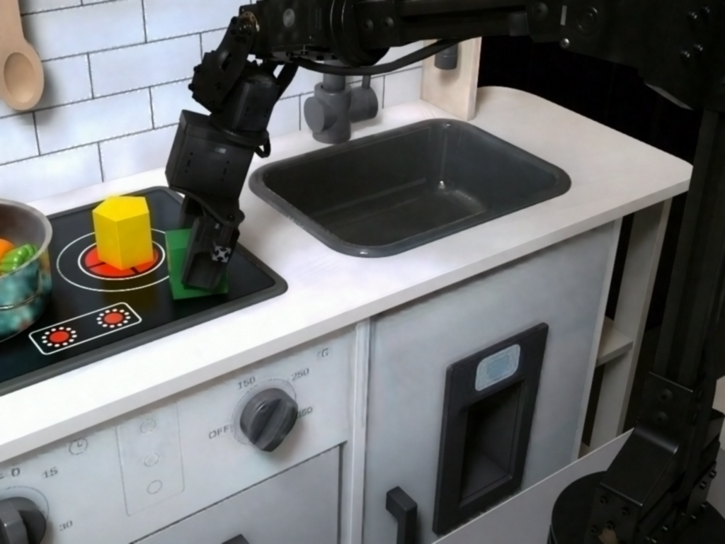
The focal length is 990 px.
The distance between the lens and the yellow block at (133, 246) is 697 mm.
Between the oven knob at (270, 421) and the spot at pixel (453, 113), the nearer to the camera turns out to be the oven knob at (270, 421).
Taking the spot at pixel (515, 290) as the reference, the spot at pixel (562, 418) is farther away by 138 mm.
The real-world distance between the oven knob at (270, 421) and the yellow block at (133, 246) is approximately 157 mm.
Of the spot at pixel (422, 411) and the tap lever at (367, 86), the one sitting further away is the tap lever at (367, 86).
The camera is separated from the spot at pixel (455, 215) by 916 mm.
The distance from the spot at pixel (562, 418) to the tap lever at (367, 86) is 360 mm.
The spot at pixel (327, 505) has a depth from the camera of 772 mm.
